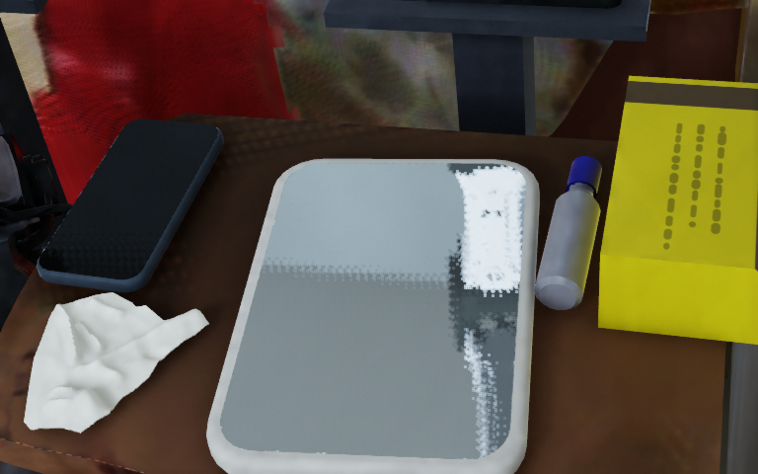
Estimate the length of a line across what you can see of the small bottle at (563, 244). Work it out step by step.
Physical size ≈ 2.5 cm
Opposite edges: (545, 240), (592, 251)
Size in the image = √((592 − 545)² + (251 − 240)²) = 48 px
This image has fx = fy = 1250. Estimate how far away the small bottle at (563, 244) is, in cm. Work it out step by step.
Distance from the camera = focal length × physical size ÷ size in the image = 1250 × 2.5 ÷ 48 = 65.1 cm
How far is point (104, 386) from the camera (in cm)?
65.8
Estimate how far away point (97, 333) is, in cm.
68.5
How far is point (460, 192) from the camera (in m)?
0.721
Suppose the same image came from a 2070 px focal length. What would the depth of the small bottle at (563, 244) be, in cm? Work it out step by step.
Distance from the camera = focal length × physical size ÷ size in the image = 2070 × 2.5 ÷ 48 = 107.8 cm
